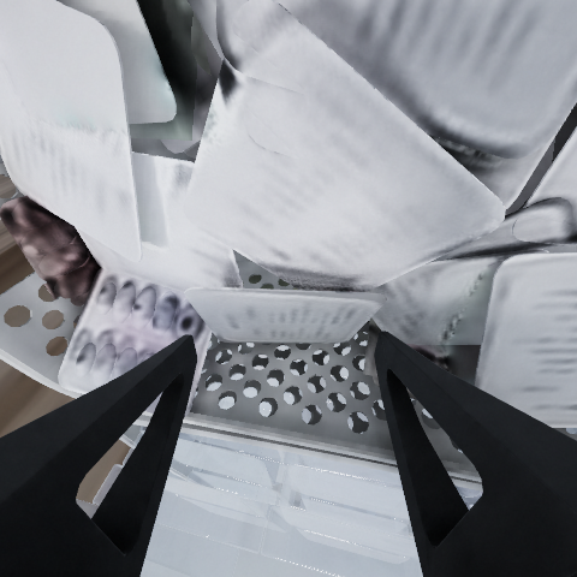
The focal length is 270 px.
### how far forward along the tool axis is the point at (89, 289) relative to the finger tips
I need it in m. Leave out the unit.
0.032

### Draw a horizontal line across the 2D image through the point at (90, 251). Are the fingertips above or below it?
below

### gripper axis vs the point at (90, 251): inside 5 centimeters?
no

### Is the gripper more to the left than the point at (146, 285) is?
no

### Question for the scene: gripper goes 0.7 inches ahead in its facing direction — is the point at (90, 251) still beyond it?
yes

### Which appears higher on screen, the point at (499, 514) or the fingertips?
the fingertips

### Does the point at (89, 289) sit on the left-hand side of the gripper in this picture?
yes

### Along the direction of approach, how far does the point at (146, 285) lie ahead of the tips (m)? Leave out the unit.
0.029

